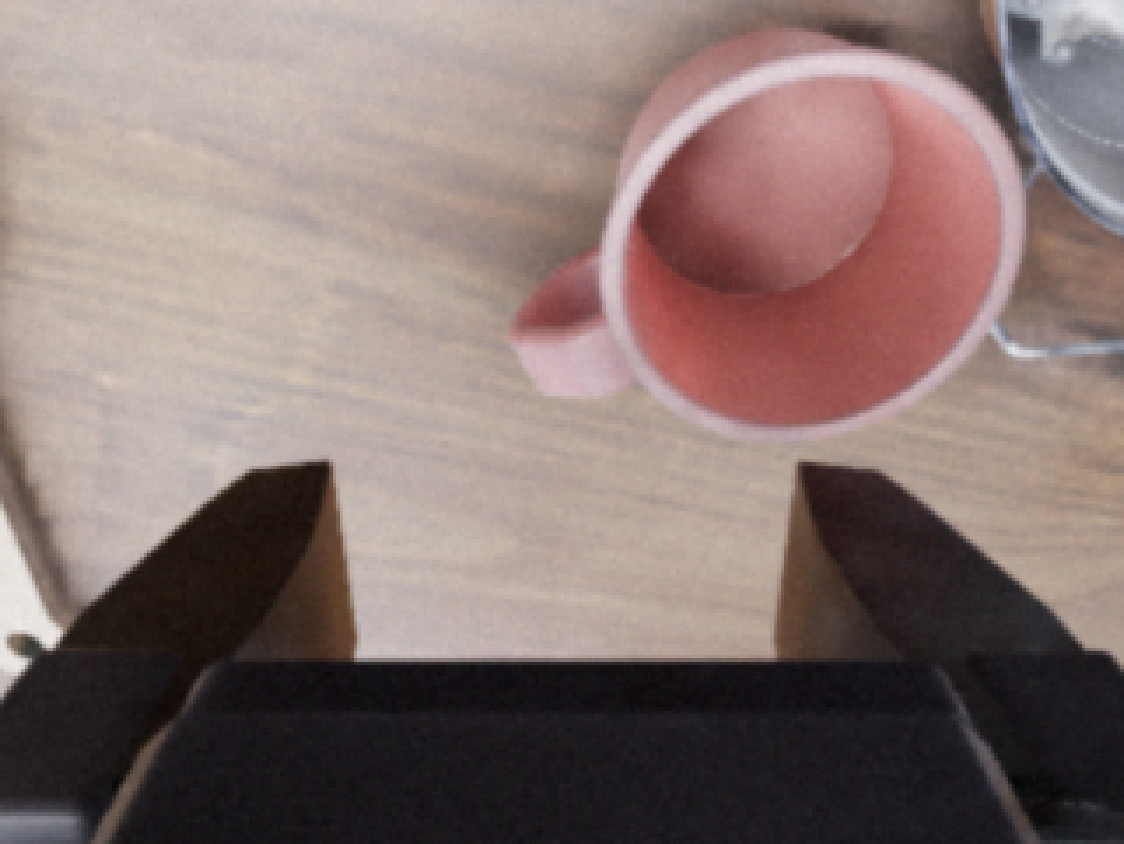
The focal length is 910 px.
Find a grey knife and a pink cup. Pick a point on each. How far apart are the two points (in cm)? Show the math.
Grey knife: at (1080, 8), depth ~ 13.9 cm
Pink cup: at (898, 239), depth ~ 15.8 cm
Difference in the image plane ~ 3.8 cm
Depth difference = 15.8 - 13.9 = 1.9 cm
Straight-line distance = sqrt(difference in the image plane**2 + depth difference**2) = sqrt(3.8**2 + 1.9**2) = 4.2 cm
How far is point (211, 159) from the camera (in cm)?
16.3
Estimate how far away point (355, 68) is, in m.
0.154
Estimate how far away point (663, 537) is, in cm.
21.4
